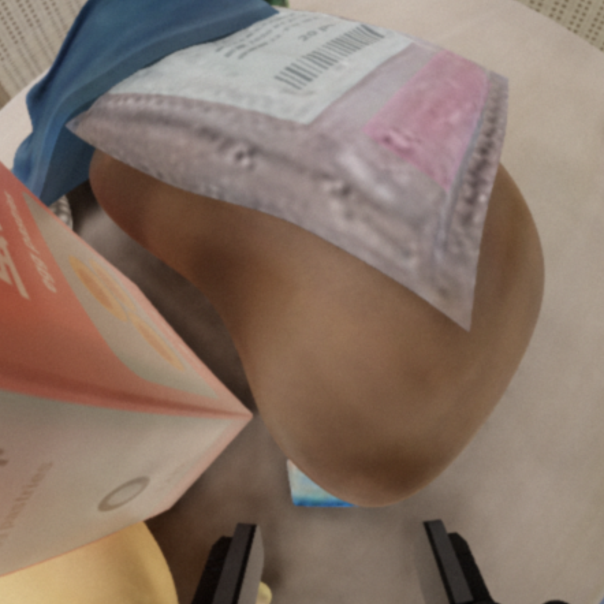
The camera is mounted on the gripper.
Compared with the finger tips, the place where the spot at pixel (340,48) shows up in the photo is higher.
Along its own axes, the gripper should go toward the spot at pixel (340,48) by 0.0 centimetres to the right and 16.3 centimetres up.
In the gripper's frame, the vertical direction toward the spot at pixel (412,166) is up.
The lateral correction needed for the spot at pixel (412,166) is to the right.
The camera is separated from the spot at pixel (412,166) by 8.4 centimetres.
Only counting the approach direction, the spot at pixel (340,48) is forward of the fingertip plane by 2.6 centimetres.
